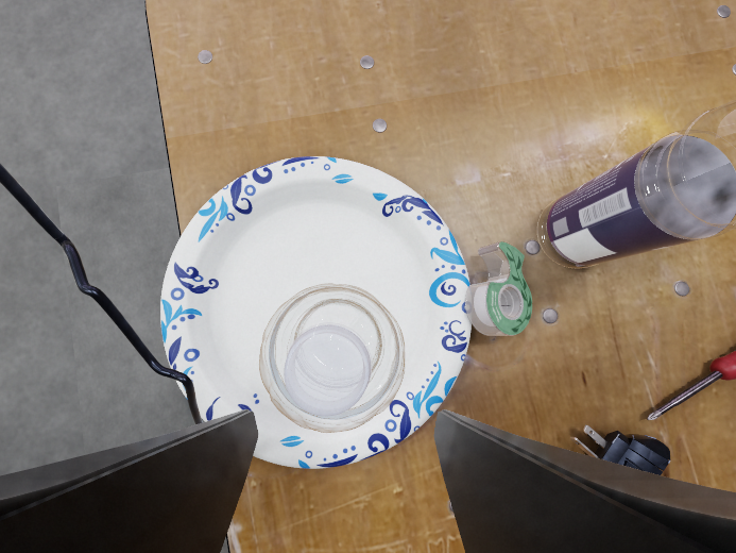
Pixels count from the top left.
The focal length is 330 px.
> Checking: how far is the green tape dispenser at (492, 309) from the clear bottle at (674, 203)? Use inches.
~4.6 inches
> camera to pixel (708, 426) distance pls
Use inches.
~11.5 inches
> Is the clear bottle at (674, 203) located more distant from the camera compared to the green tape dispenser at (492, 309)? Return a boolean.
False
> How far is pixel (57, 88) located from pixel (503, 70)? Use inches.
~56.1 inches
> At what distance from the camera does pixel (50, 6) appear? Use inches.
~43.5 inches
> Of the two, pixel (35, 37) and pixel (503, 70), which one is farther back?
Pixel (35, 37)
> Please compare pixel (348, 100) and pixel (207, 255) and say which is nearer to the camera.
Pixel (207, 255)
